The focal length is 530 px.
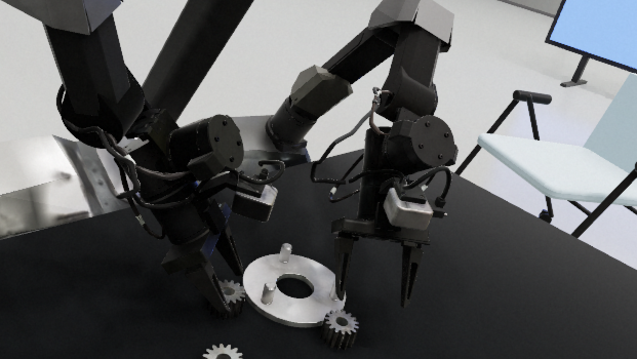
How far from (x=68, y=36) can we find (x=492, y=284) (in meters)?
0.673

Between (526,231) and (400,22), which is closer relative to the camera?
(400,22)

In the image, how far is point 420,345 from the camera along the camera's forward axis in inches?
26.04

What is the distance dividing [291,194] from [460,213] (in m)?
0.332

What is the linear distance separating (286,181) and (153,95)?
279 millimetres

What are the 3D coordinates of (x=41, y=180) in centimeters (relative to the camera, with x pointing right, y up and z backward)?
(-40.7, -0.1, -78.6)

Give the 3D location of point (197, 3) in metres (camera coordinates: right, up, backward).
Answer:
(-0.160, 0.233, -0.706)

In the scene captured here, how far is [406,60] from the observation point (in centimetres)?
67.7

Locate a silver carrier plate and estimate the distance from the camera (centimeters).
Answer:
[307, 310], 65.7 centimeters

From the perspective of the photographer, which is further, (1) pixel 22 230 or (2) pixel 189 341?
(1) pixel 22 230

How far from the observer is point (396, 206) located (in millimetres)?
542

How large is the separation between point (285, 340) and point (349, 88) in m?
0.505

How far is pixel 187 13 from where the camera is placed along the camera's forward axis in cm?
72.5

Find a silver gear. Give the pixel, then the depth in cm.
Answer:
[331,331], 61.7 cm

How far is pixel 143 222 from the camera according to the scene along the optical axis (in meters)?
0.590

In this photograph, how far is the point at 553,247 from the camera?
3.230 feet

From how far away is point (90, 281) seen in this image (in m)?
0.624

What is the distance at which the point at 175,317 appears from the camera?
0.605 m
